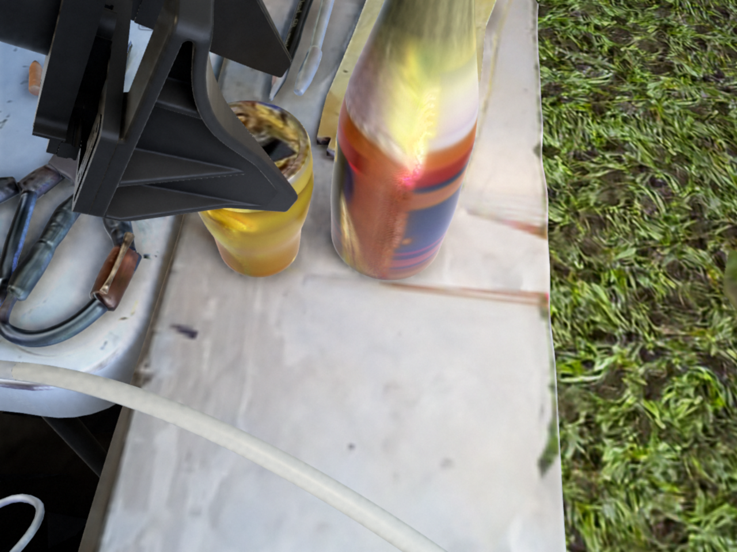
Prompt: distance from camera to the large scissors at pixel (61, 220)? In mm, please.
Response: 370 mm.

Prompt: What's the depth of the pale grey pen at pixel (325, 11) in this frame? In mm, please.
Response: 475 mm.

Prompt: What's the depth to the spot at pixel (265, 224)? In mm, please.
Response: 311 mm.

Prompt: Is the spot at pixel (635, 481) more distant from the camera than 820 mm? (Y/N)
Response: Y.

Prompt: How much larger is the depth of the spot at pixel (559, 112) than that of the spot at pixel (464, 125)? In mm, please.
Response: 1261 mm.

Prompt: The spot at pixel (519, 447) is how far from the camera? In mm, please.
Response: 328 mm.

